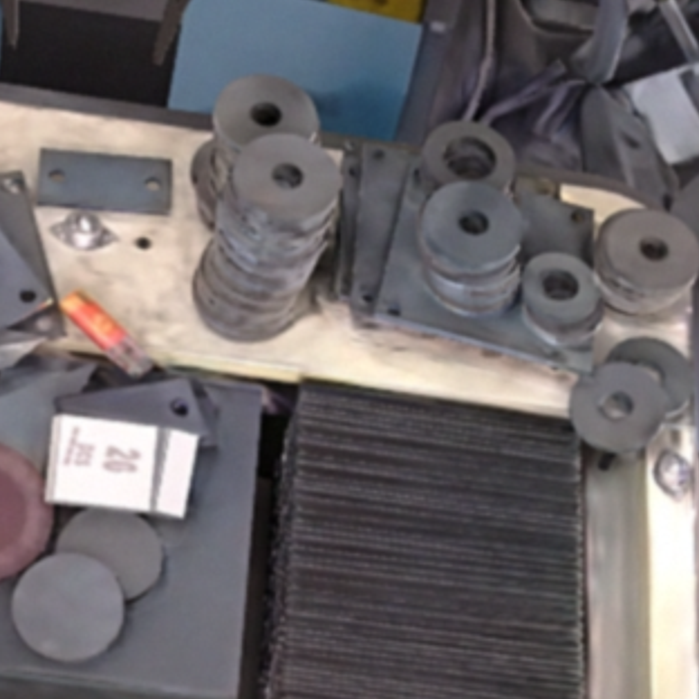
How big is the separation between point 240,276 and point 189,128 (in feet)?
0.653

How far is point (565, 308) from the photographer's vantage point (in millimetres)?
1793

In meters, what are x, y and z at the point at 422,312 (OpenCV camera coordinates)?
(0.053, -0.027, 1.793)

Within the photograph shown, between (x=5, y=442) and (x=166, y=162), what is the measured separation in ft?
0.891

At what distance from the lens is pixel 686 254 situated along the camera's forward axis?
1827 millimetres

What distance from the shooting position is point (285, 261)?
170.9 cm

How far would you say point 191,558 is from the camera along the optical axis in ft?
5.607

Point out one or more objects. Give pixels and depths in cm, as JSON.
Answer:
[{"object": "orange lighter", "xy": [124, 355], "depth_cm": 175.4}]

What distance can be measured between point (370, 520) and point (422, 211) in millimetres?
224

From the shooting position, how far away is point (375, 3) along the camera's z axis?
2.735m

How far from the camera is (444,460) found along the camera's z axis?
1.785 metres

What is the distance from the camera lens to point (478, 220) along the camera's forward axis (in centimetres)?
177.7

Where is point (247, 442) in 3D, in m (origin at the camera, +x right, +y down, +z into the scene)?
(-0.073, 0.066, 1.770)

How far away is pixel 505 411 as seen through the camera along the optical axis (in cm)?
181.1
